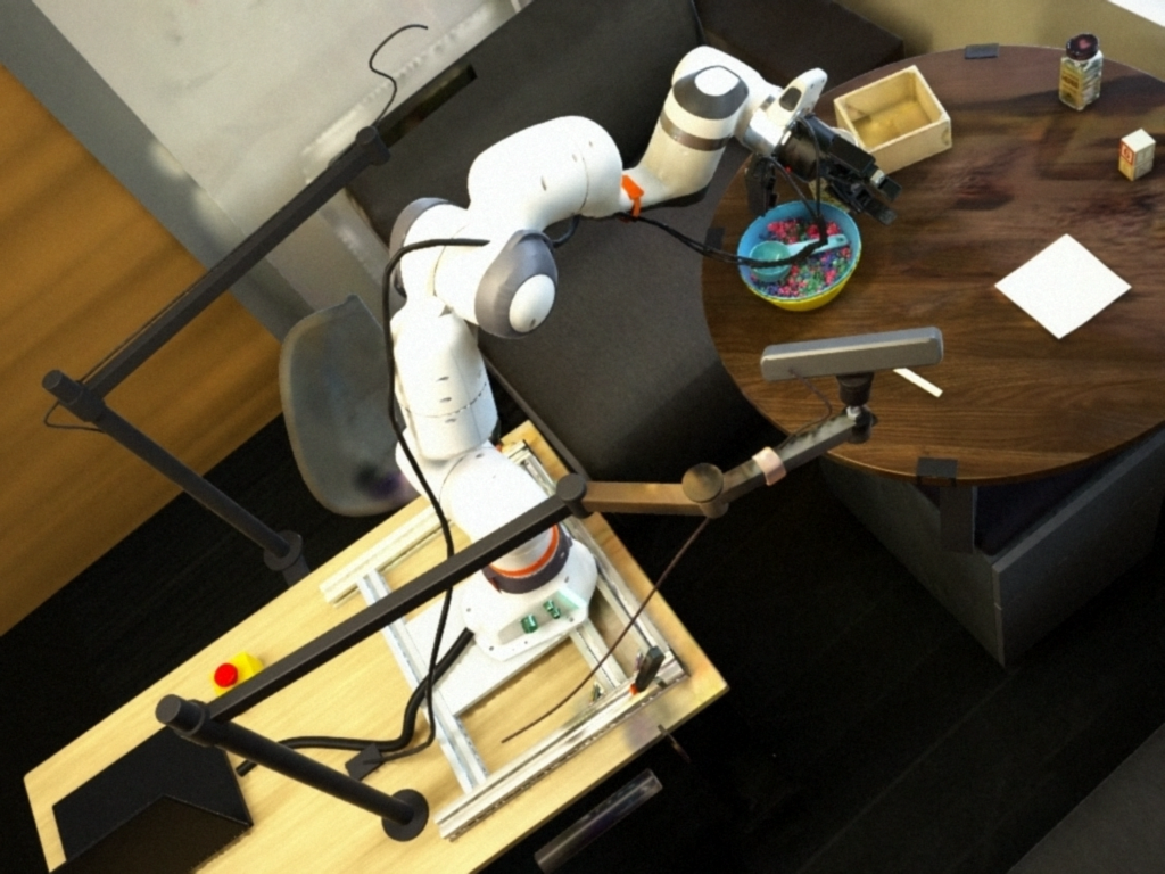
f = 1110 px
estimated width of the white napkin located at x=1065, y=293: 0.12 meters.
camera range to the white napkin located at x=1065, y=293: 1.50 meters.
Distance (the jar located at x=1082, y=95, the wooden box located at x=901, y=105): 0.26 meters.
